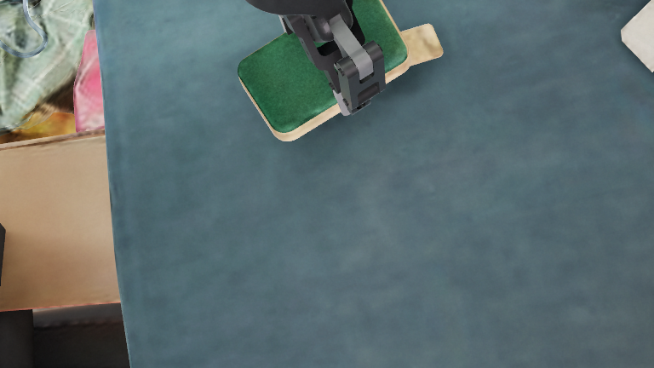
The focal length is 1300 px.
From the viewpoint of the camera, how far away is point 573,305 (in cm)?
79.7

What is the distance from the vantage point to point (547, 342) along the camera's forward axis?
31.05 inches

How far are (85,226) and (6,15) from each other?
0.279 meters

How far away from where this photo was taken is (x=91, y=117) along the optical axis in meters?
1.247

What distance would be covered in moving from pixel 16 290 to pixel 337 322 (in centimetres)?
40.1

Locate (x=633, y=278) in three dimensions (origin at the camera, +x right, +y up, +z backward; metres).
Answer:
(0.189, -0.058, -0.801)

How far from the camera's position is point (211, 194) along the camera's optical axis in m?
0.845

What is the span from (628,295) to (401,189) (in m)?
0.156

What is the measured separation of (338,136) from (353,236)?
2.80 inches

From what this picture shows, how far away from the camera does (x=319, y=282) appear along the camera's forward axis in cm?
81.5

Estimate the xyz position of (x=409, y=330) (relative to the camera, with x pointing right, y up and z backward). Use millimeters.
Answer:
(50, -90, -798)

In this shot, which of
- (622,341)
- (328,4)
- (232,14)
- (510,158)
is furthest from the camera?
(232,14)

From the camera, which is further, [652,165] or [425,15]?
[425,15]

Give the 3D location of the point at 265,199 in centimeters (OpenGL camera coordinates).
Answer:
(-4.0, -1.0, -84.1)

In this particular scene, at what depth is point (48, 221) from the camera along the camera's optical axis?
1.159 meters

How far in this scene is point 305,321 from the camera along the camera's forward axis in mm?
806

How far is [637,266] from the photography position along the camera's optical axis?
0.804 meters

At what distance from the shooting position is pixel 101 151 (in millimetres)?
1223

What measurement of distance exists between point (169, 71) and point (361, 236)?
0.180 m

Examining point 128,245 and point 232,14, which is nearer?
point 128,245

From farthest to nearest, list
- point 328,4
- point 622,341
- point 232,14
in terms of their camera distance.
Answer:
point 232,14 → point 622,341 → point 328,4

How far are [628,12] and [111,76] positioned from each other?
0.352 meters

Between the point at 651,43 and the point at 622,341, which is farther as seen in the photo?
the point at 651,43
